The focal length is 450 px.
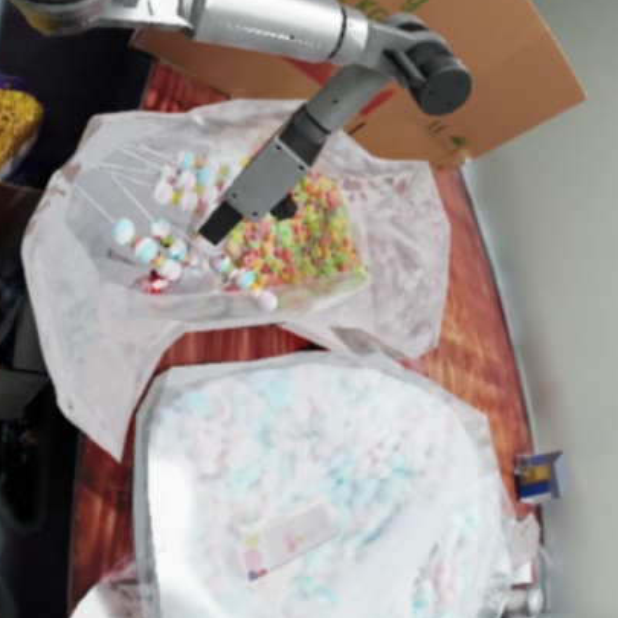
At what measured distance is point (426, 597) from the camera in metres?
0.482

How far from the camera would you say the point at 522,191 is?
4.723ft

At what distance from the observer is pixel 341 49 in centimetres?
28.1

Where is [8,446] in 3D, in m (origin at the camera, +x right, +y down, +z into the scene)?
(-0.669, 0.315, 0.807)

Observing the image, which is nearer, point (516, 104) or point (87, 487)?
point (87, 487)

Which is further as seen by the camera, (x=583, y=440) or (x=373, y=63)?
(x=583, y=440)

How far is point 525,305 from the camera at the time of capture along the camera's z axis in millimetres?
1343

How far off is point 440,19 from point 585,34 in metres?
1.254

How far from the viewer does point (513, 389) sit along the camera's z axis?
1.242 m

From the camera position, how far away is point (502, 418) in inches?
43.96

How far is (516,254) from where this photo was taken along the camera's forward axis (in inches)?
55.58

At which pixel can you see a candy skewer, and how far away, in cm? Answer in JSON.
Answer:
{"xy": [156, 226], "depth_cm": 51.8}

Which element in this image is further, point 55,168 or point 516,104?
point 55,168

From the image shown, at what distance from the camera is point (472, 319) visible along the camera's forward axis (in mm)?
1184

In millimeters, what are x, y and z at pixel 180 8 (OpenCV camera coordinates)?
(-76, -193, 231)

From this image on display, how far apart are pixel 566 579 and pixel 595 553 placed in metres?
0.113

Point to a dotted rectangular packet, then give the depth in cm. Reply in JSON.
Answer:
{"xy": [313, 525], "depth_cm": 45.8}

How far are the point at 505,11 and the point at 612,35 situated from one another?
1154 millimetres

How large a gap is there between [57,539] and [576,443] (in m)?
1.379
